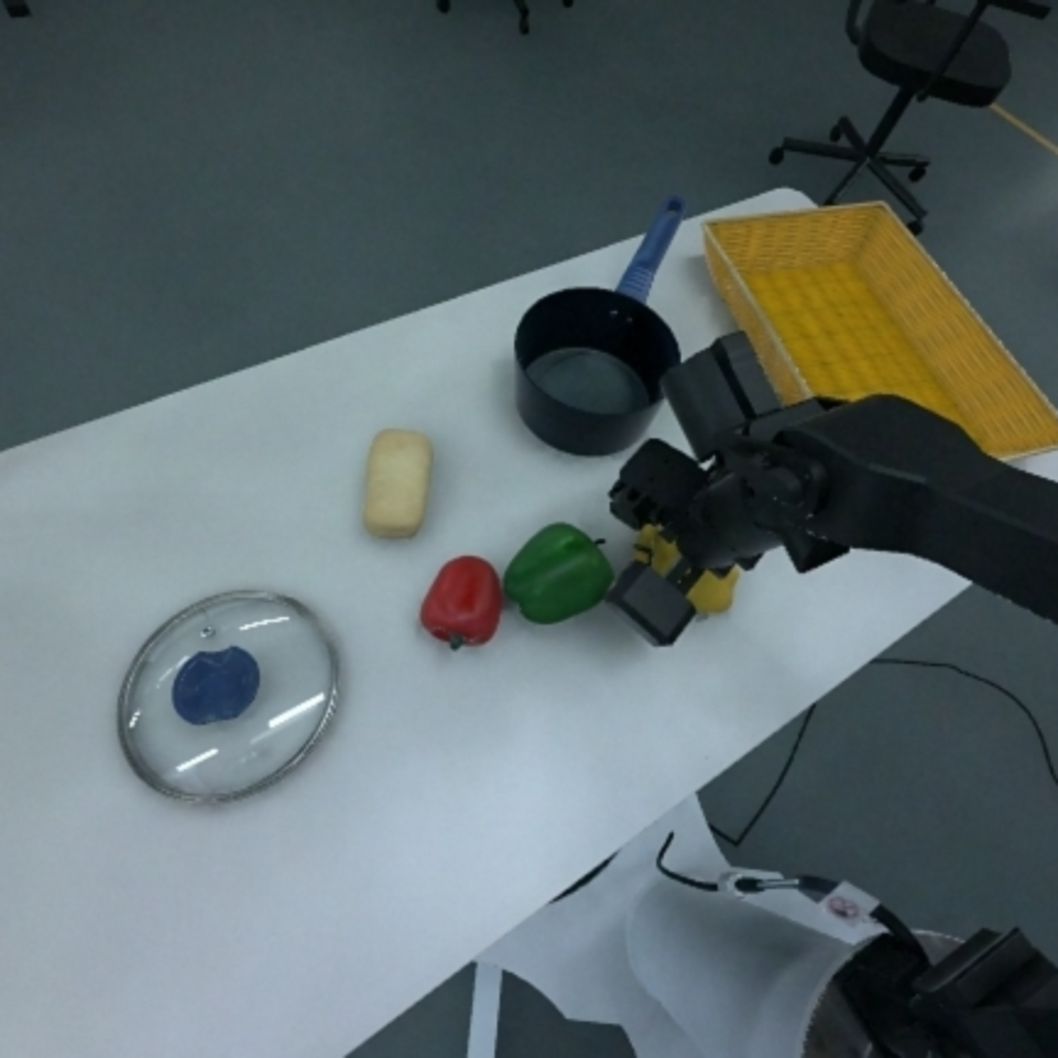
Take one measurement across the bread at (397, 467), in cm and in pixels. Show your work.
True size ≈ 11.0 cm
Edge pixels: (390, 538), (402, 429)
Size in pixels = √((402 - 390)² + (538 - 429)²) = 110 px
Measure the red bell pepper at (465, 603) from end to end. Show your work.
True size ≈ 7.7 cm
Edge pixels: (447, 641), (487, 561)
Size in pixels = √((487 - 447)² + (641 - 561)²) = 89 px
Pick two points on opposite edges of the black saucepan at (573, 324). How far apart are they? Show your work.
True size ≈ 15.9 cm
Edge pixels: (519, 323), (670, 328)
Size in pixels = √((670 - 519)² + (328 - 323)²) = 151 px
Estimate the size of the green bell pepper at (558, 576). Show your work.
True size ≈ 9.5 cm
Edge pixels: (521, 614), (597, 538)
Size in pixels = √((597 - 521)² + (614 - 538)²) = 107 px
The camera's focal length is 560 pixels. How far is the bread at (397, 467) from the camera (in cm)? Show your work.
Distance = focal length · true size / size in pixels = 560 · 11.0 / 110 = 56.0 cm
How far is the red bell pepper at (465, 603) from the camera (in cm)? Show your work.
Distance = focal length · true size / size in pixels = 560 · 7.7 / 89 = 48.4 cm
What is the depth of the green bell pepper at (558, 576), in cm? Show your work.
Distance = focal length · true size / size in pixels = 560 · 9.5 / 107 = 49.7 cm
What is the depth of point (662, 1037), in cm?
90.6
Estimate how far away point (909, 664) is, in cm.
135.2
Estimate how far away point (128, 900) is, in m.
0.400
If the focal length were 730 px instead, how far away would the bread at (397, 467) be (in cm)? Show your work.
Distance = focal length · true size / size in pixels = 730 · 11.0 / 110 = 73.0 cm
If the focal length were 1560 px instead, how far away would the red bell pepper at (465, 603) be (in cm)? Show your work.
Distance = focal length · true size / size in pixels = 1560 · 7.7 / 89 = 135.0 cm
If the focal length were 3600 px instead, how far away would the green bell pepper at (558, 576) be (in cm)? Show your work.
Distance = focal length · true size / size in pixels = 3600 · 9.5 / 107 = 319.6 cm
